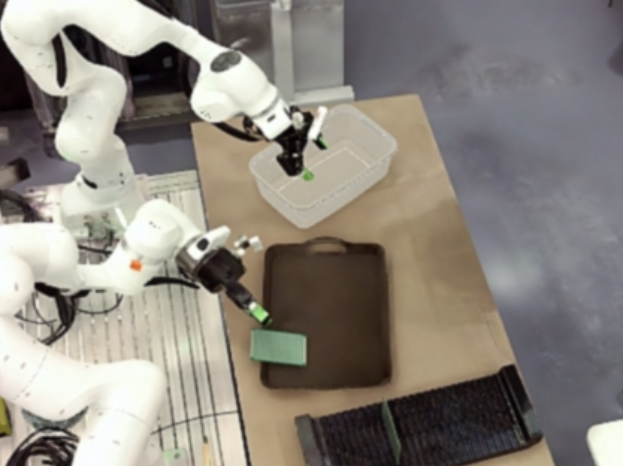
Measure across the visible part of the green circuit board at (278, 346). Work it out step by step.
True size: about 11.9 cm
Edge pixels: (251, 343), (306, 350)
Size in pixels = sqrt((306 - 251)^2 + (350 - 343)^2) = 55 px
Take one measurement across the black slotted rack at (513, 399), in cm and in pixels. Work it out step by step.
True size: about 48.1 cm
Edge pixels: (304, 461), (530, 402)
Size in pixels = sqrt((530 - 304)^2 + (461 - 402)^2) = 234 px
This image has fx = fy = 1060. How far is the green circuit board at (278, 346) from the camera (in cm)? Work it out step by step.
Distance from the camera = focal length * true size / size in pixels = 1060 * 11.9 / 55 = 229.3 cm
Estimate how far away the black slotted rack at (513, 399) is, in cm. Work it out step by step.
Distance from the camera = focal length * true size / size in pixels = 1060 * 48.1 / 234 = 217.9 cm
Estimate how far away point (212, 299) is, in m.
2.541
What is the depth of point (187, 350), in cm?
244.6
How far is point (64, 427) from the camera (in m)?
2.289
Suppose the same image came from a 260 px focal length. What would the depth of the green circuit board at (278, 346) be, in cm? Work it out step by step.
Distance from the camera = focal length * true size / size in pixels = 260 * 11.9 / 55 = 56.3 cm
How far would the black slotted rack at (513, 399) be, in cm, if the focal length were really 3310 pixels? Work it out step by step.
Distance from the camera = focal length * true size / size in pixels = 3310 * 48.1 / 234 = 680.4 cm
